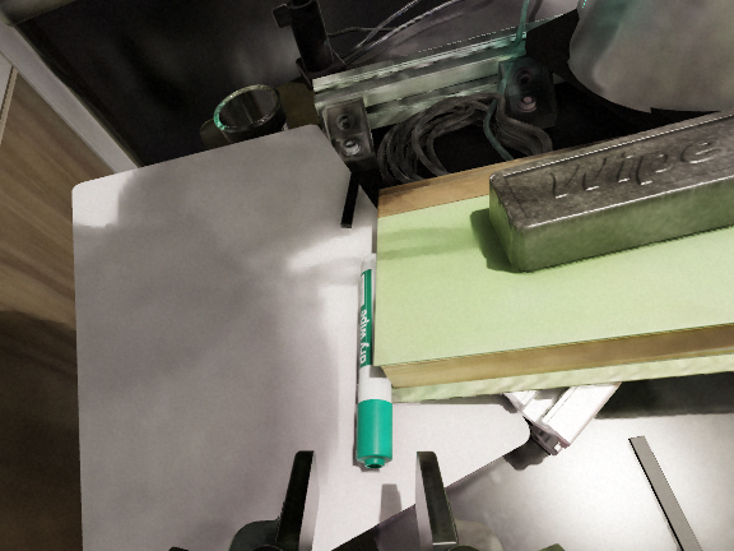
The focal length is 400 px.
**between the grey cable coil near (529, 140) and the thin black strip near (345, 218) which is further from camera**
grey cable coil

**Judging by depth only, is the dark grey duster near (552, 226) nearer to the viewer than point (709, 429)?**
Yes

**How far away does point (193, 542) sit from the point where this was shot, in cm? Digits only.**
16.7

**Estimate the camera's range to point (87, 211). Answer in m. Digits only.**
0.290

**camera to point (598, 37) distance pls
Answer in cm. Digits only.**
25.8

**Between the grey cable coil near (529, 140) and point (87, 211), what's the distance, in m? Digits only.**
0.339

